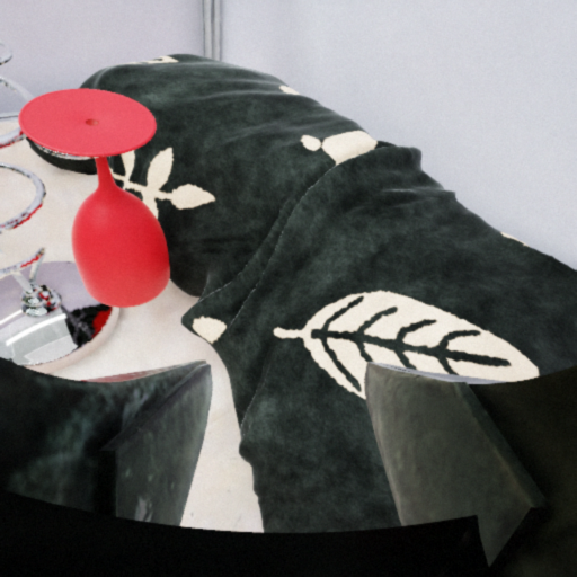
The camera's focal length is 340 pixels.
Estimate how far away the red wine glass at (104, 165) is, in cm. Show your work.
Actual size ≈ 17.7 cm
Opposite edges: (73, 89), (157, 296)
Apparent size = √((157 - 73)² + (296 - 89)²) = 223 px
Depth = focal length · actual size / apparent size = 340 · 17.7 / 223 = 27.0 cm
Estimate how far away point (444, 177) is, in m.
0.423
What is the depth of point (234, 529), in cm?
30.1
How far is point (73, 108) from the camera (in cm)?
22.7
